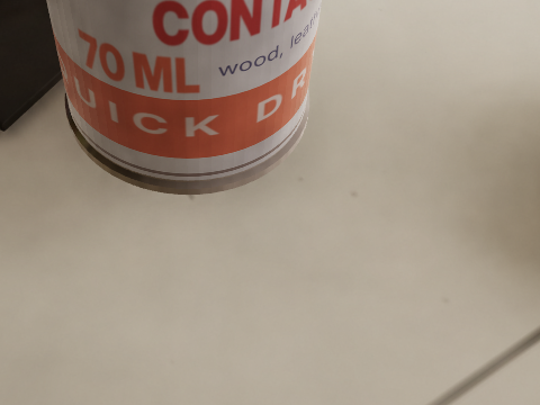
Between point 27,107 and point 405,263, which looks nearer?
point 405,263

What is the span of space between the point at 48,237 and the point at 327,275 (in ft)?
0.27

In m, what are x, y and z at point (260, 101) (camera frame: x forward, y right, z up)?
(0.166, -0.002, 0.023)

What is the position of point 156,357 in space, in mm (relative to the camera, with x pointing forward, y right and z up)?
(192, -30, -40)

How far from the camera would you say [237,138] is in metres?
0.17

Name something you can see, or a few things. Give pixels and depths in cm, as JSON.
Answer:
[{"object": "orange white can", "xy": [240, 16], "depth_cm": 14.2}]

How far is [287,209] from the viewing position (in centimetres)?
22.3

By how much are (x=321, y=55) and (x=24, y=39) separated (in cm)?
11.1

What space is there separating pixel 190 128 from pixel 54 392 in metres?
0.08

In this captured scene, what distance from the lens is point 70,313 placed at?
19.9cm

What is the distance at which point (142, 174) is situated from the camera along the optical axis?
0.18 meters

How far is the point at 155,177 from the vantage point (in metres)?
0.18

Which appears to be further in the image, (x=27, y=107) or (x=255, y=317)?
(x=27, y=107)

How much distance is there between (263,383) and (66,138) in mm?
106

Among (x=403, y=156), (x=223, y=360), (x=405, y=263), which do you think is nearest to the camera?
(x=223, y=360)

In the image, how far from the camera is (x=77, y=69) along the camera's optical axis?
164mm

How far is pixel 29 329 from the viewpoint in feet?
0.64

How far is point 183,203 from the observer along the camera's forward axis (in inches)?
8.78
